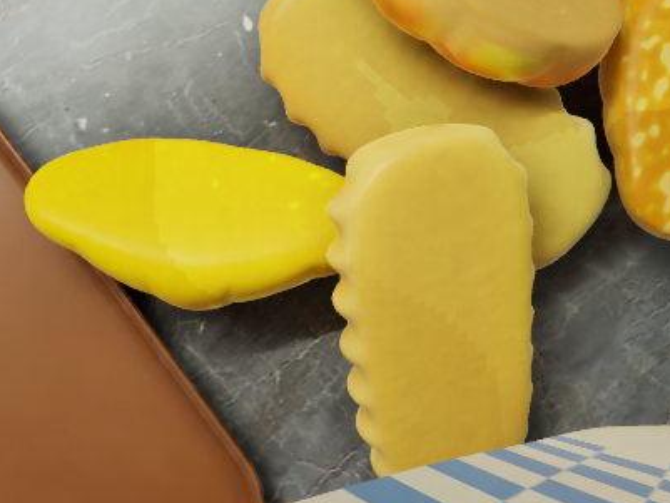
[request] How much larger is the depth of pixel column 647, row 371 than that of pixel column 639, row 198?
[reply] approx. 3.8 cm
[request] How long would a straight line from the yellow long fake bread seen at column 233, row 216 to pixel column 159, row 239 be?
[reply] approx. 2.6 cm
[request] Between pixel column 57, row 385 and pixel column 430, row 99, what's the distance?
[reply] approx. 18.0 cm
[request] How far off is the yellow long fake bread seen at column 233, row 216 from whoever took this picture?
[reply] approx. 23.2 cm
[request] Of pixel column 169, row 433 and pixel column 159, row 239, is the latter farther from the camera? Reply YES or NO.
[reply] NO
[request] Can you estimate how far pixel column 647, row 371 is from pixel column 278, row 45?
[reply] approx. 18.6 cm
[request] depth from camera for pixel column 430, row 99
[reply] approx. 23.7 cm
